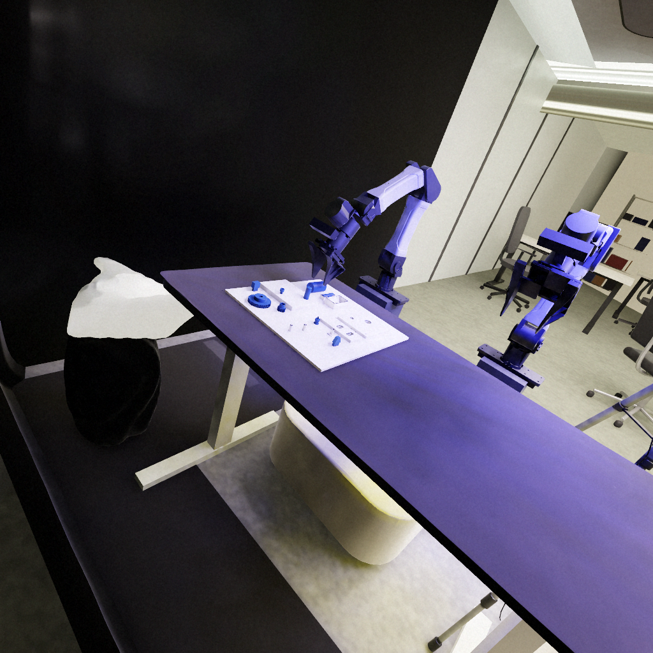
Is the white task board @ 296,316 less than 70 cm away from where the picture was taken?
Nope

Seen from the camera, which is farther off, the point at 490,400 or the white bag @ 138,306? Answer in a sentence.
The white bag @ 138,306 is further.

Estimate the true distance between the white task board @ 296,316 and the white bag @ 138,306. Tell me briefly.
Roughly 53.9 cm in a straight line.

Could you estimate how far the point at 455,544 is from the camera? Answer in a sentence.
The camera is 55.3 cm from the point at 455,544.

